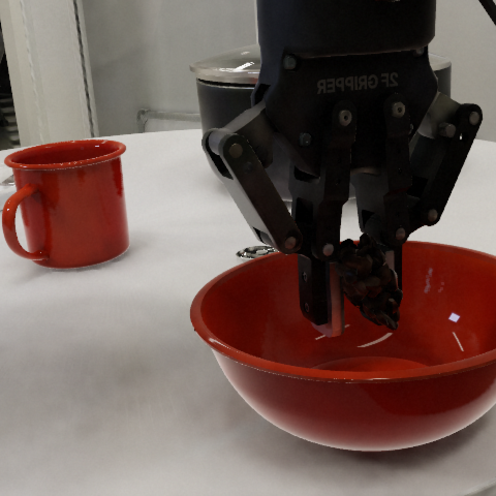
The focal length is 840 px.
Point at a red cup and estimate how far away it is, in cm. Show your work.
Location: (90, 231)
Opposite edges: (3, 207), (125, 201)
Apparent size = sqrt((125 - 3)**2 + (207 - 201)**2) = 122 px
Real size ~ 9.4 cm
Depth = focal length * real size / apparent size = 840 * 9.4 / 122 = 64.7 cm
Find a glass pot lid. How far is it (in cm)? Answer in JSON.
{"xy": [249, 69], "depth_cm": 71.4}
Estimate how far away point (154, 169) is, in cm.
93.3
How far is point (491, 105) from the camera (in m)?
1.605
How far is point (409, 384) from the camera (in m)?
0.318
